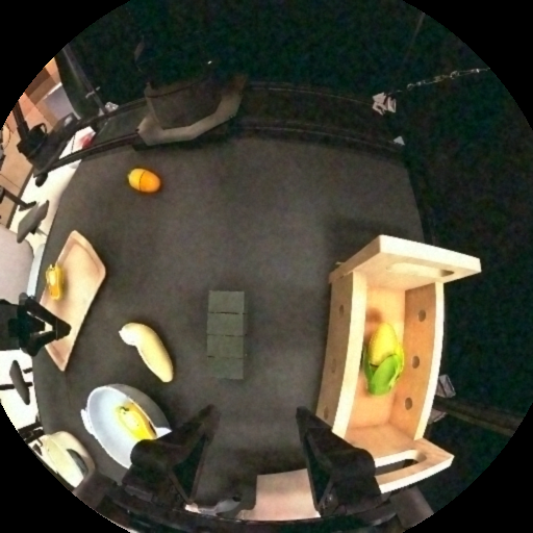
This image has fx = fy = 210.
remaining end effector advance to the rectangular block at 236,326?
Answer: roughly 6.3cm
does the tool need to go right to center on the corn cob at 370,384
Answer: yes
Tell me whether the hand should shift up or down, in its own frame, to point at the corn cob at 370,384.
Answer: down
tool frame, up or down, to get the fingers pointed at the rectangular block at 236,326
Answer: up
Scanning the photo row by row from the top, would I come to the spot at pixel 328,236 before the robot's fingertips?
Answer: yes
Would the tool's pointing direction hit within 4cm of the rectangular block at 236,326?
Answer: no
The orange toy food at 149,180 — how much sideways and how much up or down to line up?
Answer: 16.5cm left and 23.5cm up
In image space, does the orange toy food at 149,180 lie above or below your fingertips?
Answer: above
